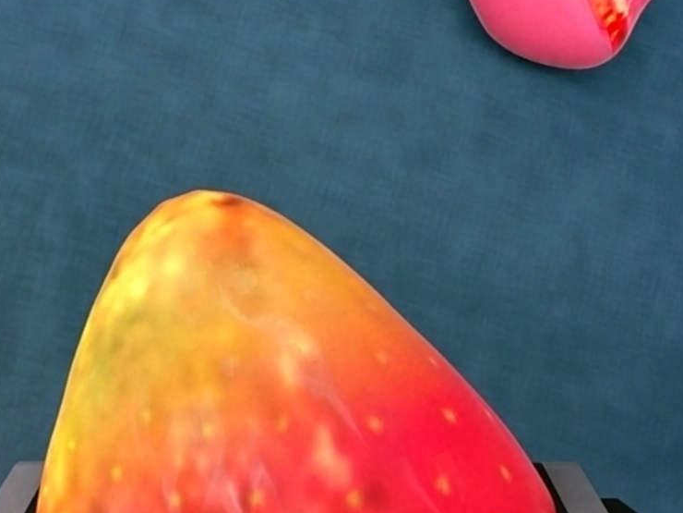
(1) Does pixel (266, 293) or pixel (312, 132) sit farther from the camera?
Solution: pixel (312, 132)
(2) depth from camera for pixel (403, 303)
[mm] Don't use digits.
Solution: three hundred fifty-seven millimetres
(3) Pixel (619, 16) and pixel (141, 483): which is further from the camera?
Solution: pixel (619, 16)
